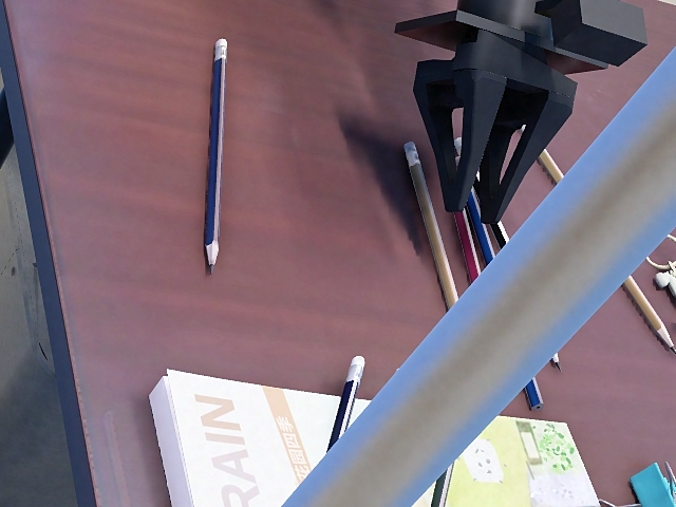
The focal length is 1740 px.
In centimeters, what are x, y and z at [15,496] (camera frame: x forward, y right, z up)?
(158.6, -29.4, -22.2)

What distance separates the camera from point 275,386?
2.830 ft

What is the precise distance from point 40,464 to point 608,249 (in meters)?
1.26

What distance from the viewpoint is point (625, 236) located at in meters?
0.35

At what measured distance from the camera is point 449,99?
3.158 feet

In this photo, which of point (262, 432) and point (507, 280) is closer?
point (507, 280)

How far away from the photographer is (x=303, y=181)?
0.98 m

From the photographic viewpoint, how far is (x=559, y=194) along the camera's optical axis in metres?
0.36

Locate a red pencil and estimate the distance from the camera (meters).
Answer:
(472, 274), 0.993 meters

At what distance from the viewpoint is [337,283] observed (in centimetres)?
93.6

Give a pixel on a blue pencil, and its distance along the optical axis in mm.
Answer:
[212,241], 898 mm

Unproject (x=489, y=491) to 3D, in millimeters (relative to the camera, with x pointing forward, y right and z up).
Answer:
(865, 75, -118)

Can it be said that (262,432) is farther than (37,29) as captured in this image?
No

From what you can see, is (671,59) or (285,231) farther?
(285,231)

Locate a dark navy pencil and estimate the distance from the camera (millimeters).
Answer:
(350, 393), 853 millimeters

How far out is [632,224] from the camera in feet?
1.14

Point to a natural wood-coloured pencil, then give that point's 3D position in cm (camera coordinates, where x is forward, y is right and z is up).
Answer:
[655, 326], at (105.0, 19.1, -4.4)

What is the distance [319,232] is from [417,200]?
0.09m

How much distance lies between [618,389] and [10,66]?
15.22 inches

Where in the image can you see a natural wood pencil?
[415, 167]

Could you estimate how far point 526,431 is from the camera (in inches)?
35.86

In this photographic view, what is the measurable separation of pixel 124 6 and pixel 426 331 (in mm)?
257
